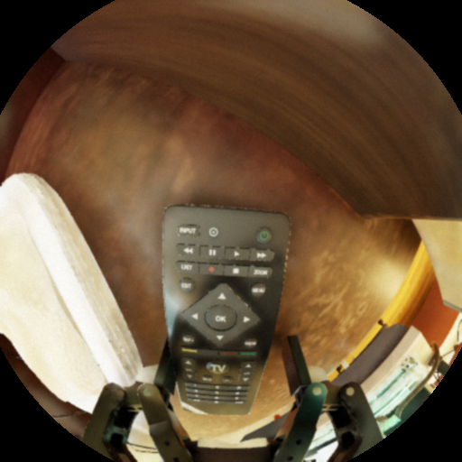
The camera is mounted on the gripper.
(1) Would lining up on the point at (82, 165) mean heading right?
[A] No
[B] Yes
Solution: A
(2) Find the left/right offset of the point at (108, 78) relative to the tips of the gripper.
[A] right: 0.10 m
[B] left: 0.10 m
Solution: B
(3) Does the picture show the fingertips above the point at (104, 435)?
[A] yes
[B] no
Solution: A
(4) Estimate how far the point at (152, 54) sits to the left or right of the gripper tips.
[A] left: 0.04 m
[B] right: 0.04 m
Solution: A
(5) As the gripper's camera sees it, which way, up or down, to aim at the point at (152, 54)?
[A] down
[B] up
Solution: B
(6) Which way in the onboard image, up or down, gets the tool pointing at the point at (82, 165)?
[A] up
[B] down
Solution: A
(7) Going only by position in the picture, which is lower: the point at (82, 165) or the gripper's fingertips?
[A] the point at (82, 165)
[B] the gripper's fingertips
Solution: B
